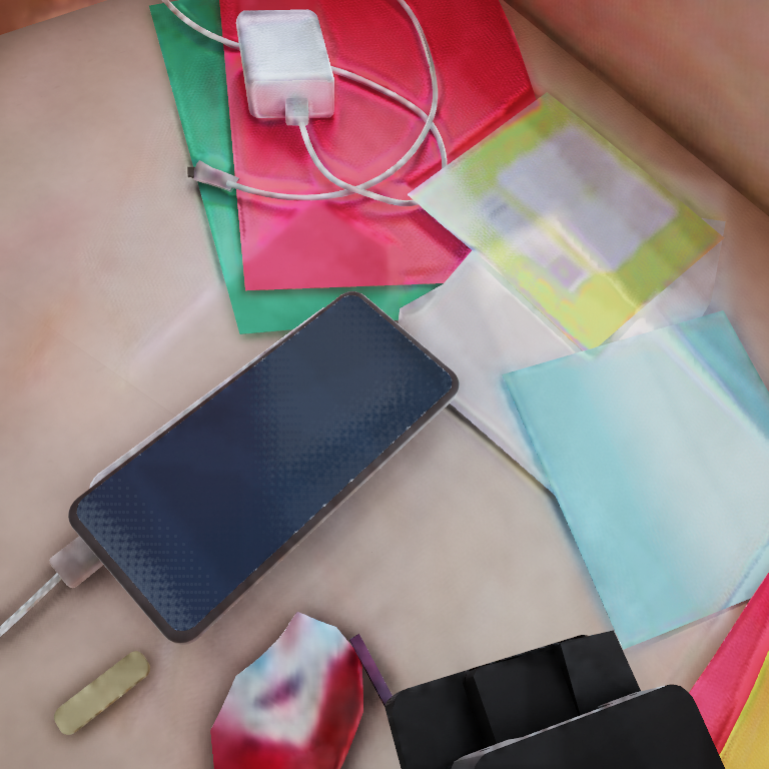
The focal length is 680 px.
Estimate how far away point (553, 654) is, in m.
0.186
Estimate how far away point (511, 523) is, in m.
0.338
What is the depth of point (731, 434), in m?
0.370
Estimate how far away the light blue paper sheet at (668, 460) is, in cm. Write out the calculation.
Actual span ≈ 14.6 cm
Endpoints: (616, 341), (732, 605)
Span in the image = √((732 − 616)² + (605 − 341)²) = 288 px
Distance from the camera = focal length × actual span ÷ span in the image = 680 × 14.6 ÷ 288 = 34.5 cm
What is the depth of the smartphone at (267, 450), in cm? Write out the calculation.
Actual span ≈ 16.8 cm
Endpoints: (120, 584), (403, 329)
Span in the image = √((403 − 120)² + (584 − 329)²) = 381 px
Distance from the camera = focal length × actual span ÷ span in the image = 680 × 16.8 ÷ 381 = 30.0 cm
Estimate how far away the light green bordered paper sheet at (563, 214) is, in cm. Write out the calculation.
Actual span ≈ 15.1 cm
Endpoints: (481, 141), (655, 296)
Span in the image = √((655 − 481)² + (296 − 141)²) = 233 px
Distance from the camera = focal length × actual span ÷ span in the image = 680 × 15.1 ÷ 233 = 44.1 cm
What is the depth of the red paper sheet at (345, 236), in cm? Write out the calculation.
Actual span ≈ 12.6 cm
Endpoints: (241, 240), (451, 232)
Span in the image = √((451 − 241)² + (240 − 232)²) = 210 px
Distance from the camera = focal length × actual span ÷ span in the image = 680 × 12.6 ÷ 210 = 40.8 cm
